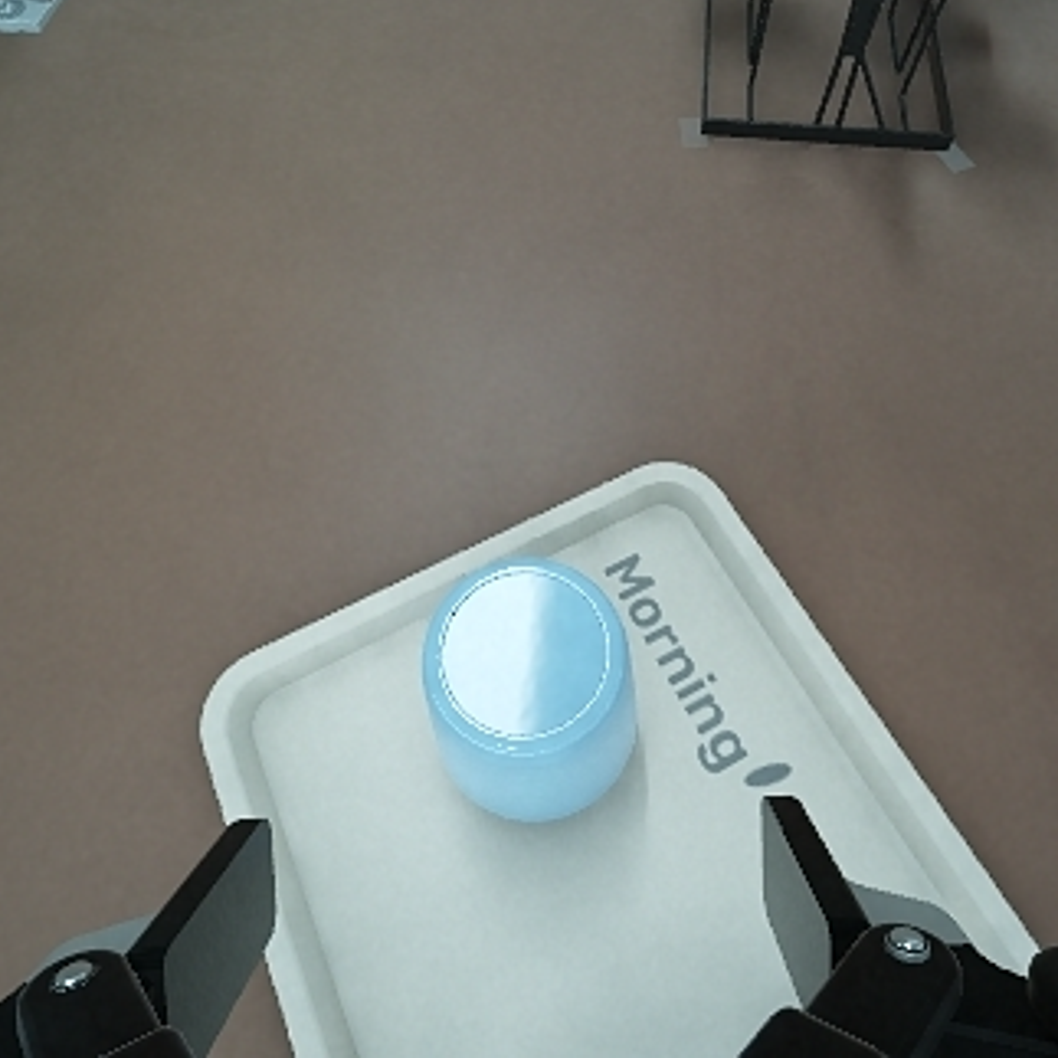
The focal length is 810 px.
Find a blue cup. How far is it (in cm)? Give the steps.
Location: (529, 686)
Endpoints: (429, 710), (631, 669)
Apparent size = sqrt((631 - 429)^2 + (710 - 669)^2) = 206 px
Real size ≈ 5.6 cm
Depth = focal length * real size / apparent size = 810 * 5.6 / 206 = 22.0 cm
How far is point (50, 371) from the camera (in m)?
0.373
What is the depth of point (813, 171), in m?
0.434
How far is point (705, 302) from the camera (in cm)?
39.1
